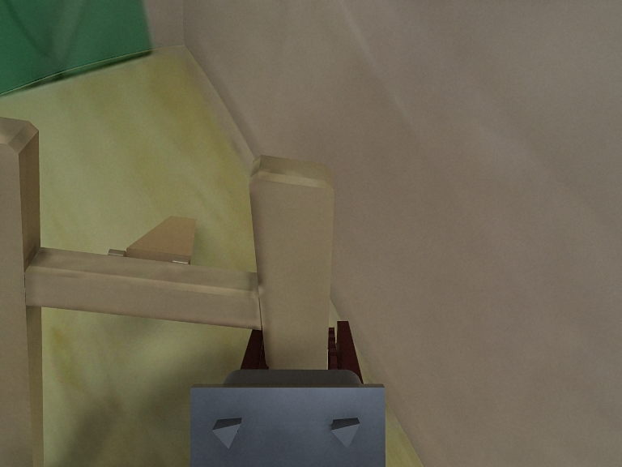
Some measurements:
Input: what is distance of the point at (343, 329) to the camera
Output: 0.161 m
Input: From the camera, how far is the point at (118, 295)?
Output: 0.126 m
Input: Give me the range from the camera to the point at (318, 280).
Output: 0.121 m
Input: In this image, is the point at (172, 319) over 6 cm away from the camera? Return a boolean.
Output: True
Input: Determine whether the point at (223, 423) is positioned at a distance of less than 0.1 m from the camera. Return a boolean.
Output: True
